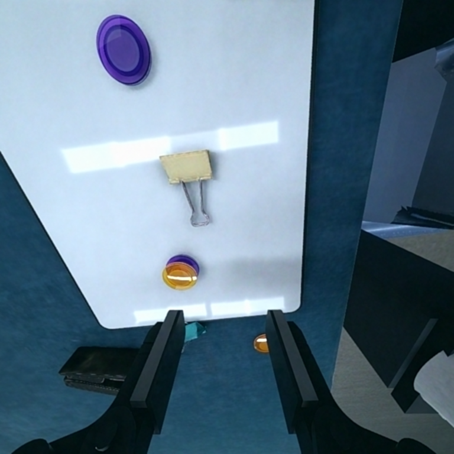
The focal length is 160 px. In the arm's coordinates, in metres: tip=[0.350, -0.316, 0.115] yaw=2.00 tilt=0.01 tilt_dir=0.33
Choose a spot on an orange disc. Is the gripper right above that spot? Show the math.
Orange disc: pixel (175, 276)
Where the gripper would land: (226, 259)
Error right in the picture ≈ -0.044 m
Error up in the picture ≈ -0.007 m
Picture right, in the arm's axes = (cos(yaw), sin(yaw)) = (cos(2.00), sin(2.00)) = (-0.416, 0.909)
Picture up, in the arm's axes = (-sin(yaw), cos(yaw)) = (-0.909, -0.416)
Move = error right × picture right + error up × picture up = -0.044 × (-0.416, 0.909) + (-0.007) × (-0.909, -0.416) = (0.025, -0.037) m
Goal = tip + move = (0.350, -0.316) + (0.025, -0.037) = (0.375, -0.353) m
Distance to move = √(0.025² + (-0.037)²) = 0.045 m
Lined up (within 0.02 m)? 0.045 ≥ 0.02, so no
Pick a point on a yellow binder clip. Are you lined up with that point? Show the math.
Yellow binder clip: pixel (176, 166)
Where the gripper would land: (226, 259)
Error right in the picture ≈ -0.034 m
Error up in the picture ≈ 0.082 m
Picture right, in the arm's axes = (cos(yaw), sin(yaw)) = (cos(2.00), sin(2.00)) = (-0.416, 0.909)
Picture up, in the arm's axes = (-sin(yaw), cos(yaw)) = (-0.909, -0.416)
Move = error right × picture right + error up × picture up = -0.034 × (-0.416, 0.909) + 0.082 × (-0.909, -0.416) = (-0.060, -0.065) m
Goal = tip + move = (0.350, -0.316) + (-0.060, -0.065) = (0.290, -0.381) m
Distance to move = √((-0.060)² + (-0.065)²) = 0.088 m
Lined up (within 0.02 m)? 0.088 ≥ 0.02, so no
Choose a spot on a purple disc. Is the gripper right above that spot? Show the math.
Purple disc: pixel (125, 46)
Where the gripper would land: (226, 259)
Error right in the picture ≈ -0.057 m
Error up in the picture ≈ 0.144 m
Picture right, in the arm's axes = (cos(yaw), sin(yaw)) = (cos(2.00), sin(2.00)) = (-0.416, 0.909)
Picture up, in the arm's axes = (-sin(yaw), cos(yaw)) = (-0.909, -0.416)
Move = error right × picture right + error up × picture up = -0.057 × (-0.416, 0.909) + 0.144 × (-0.909, -0.416) = (-0.107, -0.112) m
Goal = tip + move = (0.350, -0.316) + (-0.107, -0.112) = (0.243, -0.428) m
Distance to move = √((-0.107)² + (-0.112)²) = 0.155 m
Lined up (within 0.02 m)? 0.155 ≥ 0.02, so no
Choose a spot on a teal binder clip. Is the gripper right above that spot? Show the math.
Teal binder clip: pixel (193, 334)
Where the gripper would land: (226, 259)
Error right in the picture ≈ -0.034 m
Error up in the picture ≈ -0.081 m
Picture right, in the arm's axes = (cos(yaw), sin(yaw)) = (cos(2.00), sin(2.00)) = (-0.416, 0.909)
Picture up, in the arm's axes = (-sin(yaw), cos(yaw)) = (-0.909, -0.416)
Move = error right × picture right + error up × picture up = -0.034 × (-0.416, 0.909) + (-0.081) × (-0.909, -0.416) = (0.088, 0.003) m
Goal = tip + move = (0.350, -0.316) + (0.088, 0.003) = (0.438, -0.313) m
Distance to move = √(0.088² + 0.003²) = 0.088 m
Lined up (within 0.02 m)? 0.088 ≥ 0.02, so no
